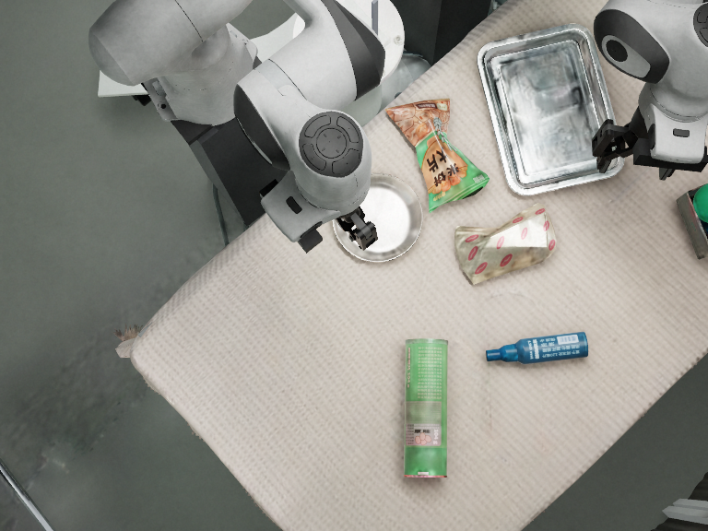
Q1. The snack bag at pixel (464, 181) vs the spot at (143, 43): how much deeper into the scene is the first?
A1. 1.1ft more distance.

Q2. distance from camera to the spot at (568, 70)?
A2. 6.6ft or so.

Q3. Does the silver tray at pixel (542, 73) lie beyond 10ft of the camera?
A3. No

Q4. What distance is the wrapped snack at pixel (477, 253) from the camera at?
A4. Somewhere near 6.4ft.

